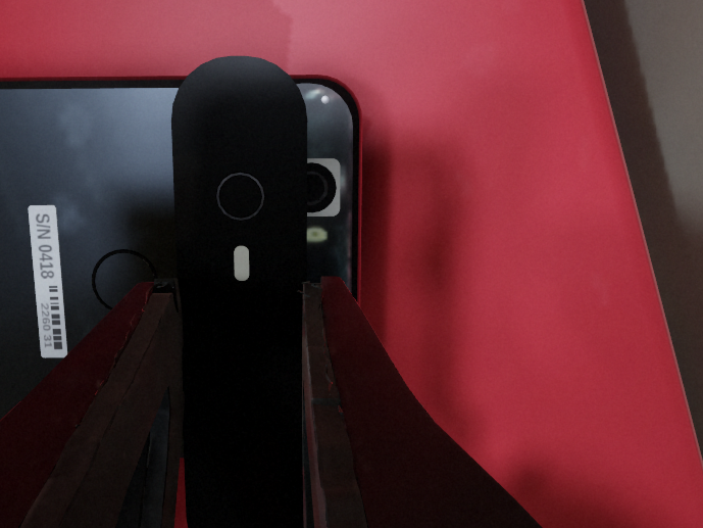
Operator: Is it point (150, 309) or point (115, 410) that's closer to the camera?
Robot: point (115, 410)
Operator: Point (86, 94): how much farther than point (268, 517) in inches?
Robot: 0.9 inches
Operator: Distance of point (663, 239) relative to point (115, 410) in inches?
Robot: 6.1 inches
Operator: Point (680, 198) — depth in inches?
Robot: 6.5 inches
Operator: I'd like the distance from the camera to point (236, 178). [inches]
Robot: 3.6 inches
Operator: What's the camera's distance to point (663, 239) in inches?
Robot: 7.1 inches
